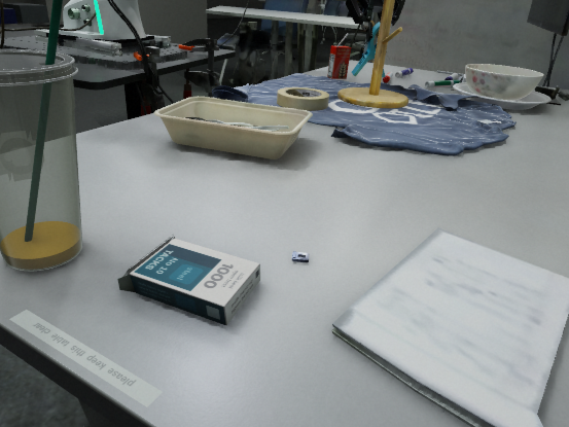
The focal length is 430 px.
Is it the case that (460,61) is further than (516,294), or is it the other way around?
(460,61)

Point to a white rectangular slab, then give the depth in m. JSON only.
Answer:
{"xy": [475, 327], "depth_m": 0.328}

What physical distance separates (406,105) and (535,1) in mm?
908

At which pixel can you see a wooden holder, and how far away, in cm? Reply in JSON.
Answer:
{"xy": [394, 101], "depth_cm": 96.3}

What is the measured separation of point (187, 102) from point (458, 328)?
56.9cm

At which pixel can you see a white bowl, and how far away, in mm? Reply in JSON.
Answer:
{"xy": [514, 89], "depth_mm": 1032}

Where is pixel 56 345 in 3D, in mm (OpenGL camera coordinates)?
(-157, -91, -286)

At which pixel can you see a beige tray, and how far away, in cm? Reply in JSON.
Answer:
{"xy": [184, 131], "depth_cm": 63.4}

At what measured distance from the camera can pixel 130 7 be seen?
1.019m

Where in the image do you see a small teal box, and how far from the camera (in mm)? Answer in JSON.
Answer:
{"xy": [168, 283], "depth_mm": 320}

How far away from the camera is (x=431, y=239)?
17.45 inches

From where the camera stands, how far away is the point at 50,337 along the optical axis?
29.1 cm

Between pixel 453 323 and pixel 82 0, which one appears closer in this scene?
pixel 453 323

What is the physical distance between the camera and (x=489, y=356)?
30.2 centimetres

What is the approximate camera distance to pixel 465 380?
279 mm

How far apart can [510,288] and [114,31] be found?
1.006 metres

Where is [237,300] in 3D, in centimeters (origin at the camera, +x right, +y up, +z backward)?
(-3.6, -6.7, -32.3)

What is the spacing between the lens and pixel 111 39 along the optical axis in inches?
39.47

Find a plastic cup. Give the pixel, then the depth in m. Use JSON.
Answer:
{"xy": [12, 187], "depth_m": 0.311}

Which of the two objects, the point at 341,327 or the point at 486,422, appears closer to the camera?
the point at 486,422

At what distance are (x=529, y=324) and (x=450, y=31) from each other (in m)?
1.917

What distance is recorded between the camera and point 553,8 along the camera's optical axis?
1.217m

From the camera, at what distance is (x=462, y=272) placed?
39.5 cm
